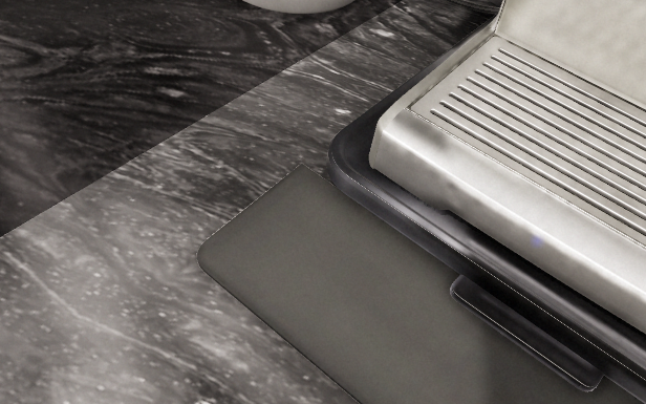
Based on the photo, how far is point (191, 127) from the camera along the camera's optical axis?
20.53 inches

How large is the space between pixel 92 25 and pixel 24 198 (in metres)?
0.20

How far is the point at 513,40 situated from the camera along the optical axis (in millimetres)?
518

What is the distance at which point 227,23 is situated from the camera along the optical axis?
61.7cm

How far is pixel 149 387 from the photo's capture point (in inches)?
14.94

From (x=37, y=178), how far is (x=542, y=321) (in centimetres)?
35.1

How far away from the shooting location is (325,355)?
0.40 metres

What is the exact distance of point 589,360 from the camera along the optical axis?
409mm

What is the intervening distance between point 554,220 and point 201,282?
221mm

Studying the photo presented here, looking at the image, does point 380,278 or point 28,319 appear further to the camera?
point 380,278

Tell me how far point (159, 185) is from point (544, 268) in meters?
0.27

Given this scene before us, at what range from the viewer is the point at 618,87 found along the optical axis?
488 millimetres

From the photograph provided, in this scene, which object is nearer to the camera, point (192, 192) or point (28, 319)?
point (28, 319)

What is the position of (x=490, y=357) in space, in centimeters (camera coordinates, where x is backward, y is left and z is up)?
(-41.4, -10.2, -9.5)

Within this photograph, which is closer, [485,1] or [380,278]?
[380,278]

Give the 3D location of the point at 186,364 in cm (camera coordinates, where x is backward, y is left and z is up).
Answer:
(-39.1, 7.9, -9.4)

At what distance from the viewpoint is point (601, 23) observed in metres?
0.47
